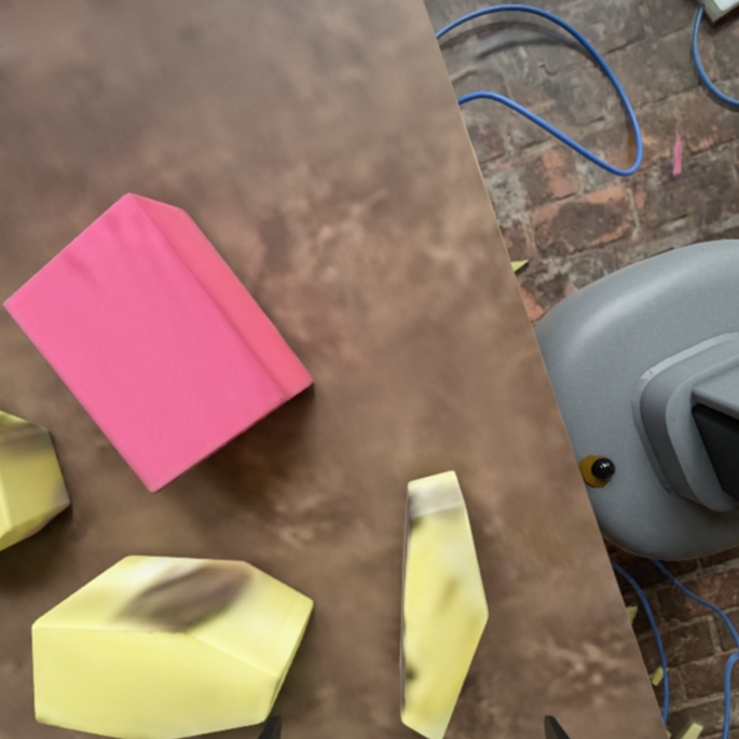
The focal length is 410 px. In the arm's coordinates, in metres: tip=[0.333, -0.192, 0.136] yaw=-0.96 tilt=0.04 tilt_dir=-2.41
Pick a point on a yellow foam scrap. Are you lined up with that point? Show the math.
Yellow foam scrap: pixel (445, 565)
Going straight down, the gripper lands at: (410, 585)
Error right in the image ≈ 0.014 m
Error up in the image ≈ 0.008 m
Image right, in the arm's axes = (cos(yaw), sin(yaw)) = (cos(-0.96), sin(-0.96)) = (0.574, -0.819)
Image up, in the arm's axes = (-sin(yaw), cos(yaw)) = (0.819, 0.574)
Move = error right × image right + error up × image up = 0.014 × (0.574, -0.819) + 0.008 × (0.819, 0.574) = (0.015, -0.007) m
Target = tip + move = (0.333, -0.192) + (0.015, -0.007) = (0.348, -0.199) m
Length of the move = √(0.015² + (-0.007)²) = 0.017 m
Lined up (within 0.02 m)? 0.017 < 0.02, so yes
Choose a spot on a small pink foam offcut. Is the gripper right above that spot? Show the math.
Small pink foam offcut: pixel (213, 367)
Going straight down, the gripper lands at: (410, 585)
Error right in the image ≈ -0.071 m
Error up in the image ≈ 0.092 m
Image right, in the arm's axes = (cos(yaw), sin(yaw)) = (cos(-0.96), sin(-0.96)) = (0.574, -0.819)
Image up, in the arm's axes = (-sin(yaw), cos(yaw)) = (0.819, 0.574)
Move = error right × image right + error up × image up = -0.071 × (0.574, -0.819) + 0.092 × (0.819, 0.574) = (0.035, 0.111) m
Target = tip + move = (0.333, -0.192) + (0.035, 0.111) = (0.368, -0.081) m
Length of the move = √(0.035² + 0.111²) = 0.116 m
Lined up (within 0.02 m)? 0.116 ≥ 0.02, so no
